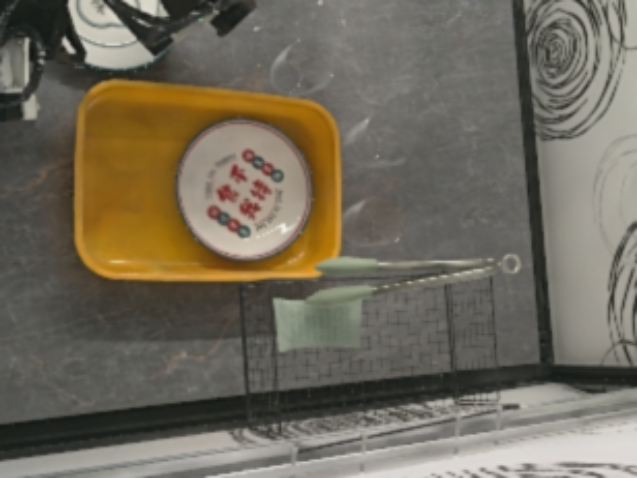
The point at x=135, y=340 farther than the long utensil @ x=329, y=299 by in m? Leave out the unit.
Answer:
0.27
Any idea how far the white plate @ x=224, y=201 is from the long utensil @ x=329, y=299 in m? Leave out the unit.
Answer:
0.37
Tell me the distance between the camera and the white plate @ x=224, y=201. Use m. Leave out the unit.
Answer:
1.34
Pick the farther one: the point at x=54, y=450 or the point at x=439, y=251.
Answer:
point at x=439, y=251
What's the camera depth reading for the point at x=528, y=110 in m? Leave out the unit.
Answer:
1.67
Estimate depth: the point at x=243, y=210. Use m. Leave out the unit.
Answer:
1.35
depth of the point at x=255, y=205
Use m. Leave out the unit.
Answer:
1.36
If I'm looking through this camera, how far away is the point at x=458, y=94 in m? Leave out the unit.
Answer:
1.54
